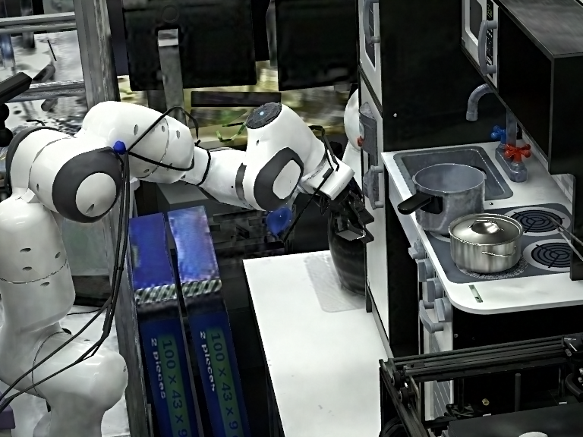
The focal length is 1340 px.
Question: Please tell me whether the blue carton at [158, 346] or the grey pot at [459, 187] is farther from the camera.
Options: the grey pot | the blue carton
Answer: the blue carton

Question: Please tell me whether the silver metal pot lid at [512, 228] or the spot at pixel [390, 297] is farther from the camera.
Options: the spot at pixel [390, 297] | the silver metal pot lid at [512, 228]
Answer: the spot at pixel [390, 297]

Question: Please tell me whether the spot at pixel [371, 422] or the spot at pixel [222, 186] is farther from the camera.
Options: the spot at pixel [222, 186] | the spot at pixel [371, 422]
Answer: the spot at pixel [371, 422]

